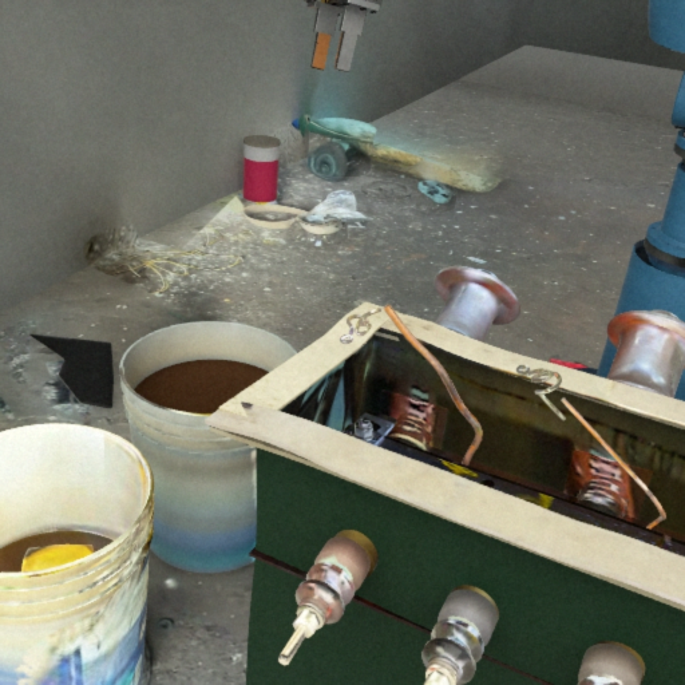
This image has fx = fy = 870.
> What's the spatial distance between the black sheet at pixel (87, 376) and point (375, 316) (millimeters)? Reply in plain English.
About 1192 mm.
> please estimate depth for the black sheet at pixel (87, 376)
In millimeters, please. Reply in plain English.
It's 2045 mm away.
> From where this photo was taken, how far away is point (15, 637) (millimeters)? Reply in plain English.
That's 1093 mm.
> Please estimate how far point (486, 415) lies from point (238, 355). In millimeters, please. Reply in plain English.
Approximately 709 mm.
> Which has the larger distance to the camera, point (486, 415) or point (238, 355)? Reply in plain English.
Point (238, 355) is further away.
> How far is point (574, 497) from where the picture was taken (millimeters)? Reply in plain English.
That's 1009 mm.
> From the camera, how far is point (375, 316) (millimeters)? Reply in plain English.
About 1045 mm from the camera.
